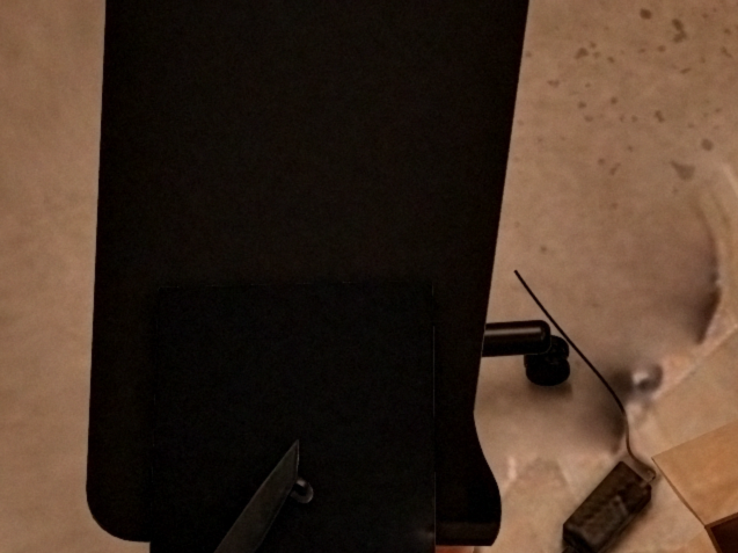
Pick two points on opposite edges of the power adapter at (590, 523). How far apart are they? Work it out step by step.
Real span ≈ 5.5 cm
Opposite edges: (574, 510), (613, 543)
Apparent span = √((613 − 574)² + (543 − 510)²) = 51 px
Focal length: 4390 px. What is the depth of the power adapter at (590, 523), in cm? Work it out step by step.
Distance from the camera = focal length × real span / apparent span = 4390 × 5.5 / 51 = 473.4 cm
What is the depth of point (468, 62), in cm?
422.2
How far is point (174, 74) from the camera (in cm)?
421.8
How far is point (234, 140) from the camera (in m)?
4.178
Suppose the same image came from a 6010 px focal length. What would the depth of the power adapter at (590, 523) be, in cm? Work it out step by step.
Distance from the camera = focal length × real span / apparent span = 6010 × 5.5 / 51 = 648.1 cm
